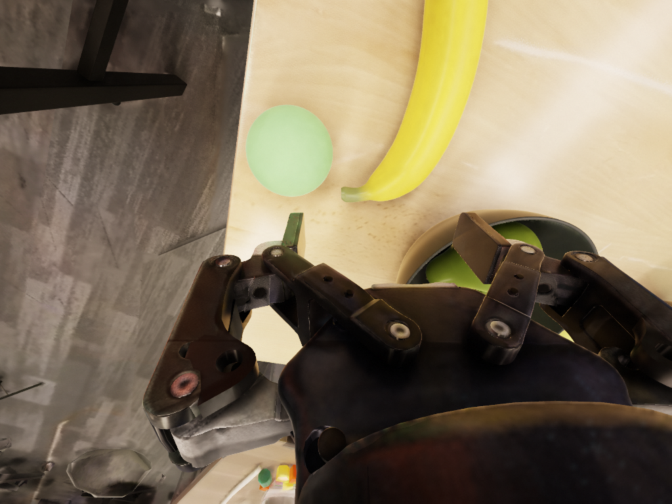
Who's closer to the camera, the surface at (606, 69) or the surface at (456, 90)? surface at (456, 90)
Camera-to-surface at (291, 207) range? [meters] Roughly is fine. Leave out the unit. 0.24
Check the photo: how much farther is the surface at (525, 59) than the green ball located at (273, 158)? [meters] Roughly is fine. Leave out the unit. 0.03
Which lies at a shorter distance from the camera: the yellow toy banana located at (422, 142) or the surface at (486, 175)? yellow toy banana located at (422, 142)
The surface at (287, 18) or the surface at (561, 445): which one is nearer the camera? surface at (561, 445)
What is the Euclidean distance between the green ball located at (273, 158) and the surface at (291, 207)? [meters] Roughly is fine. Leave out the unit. 0.08
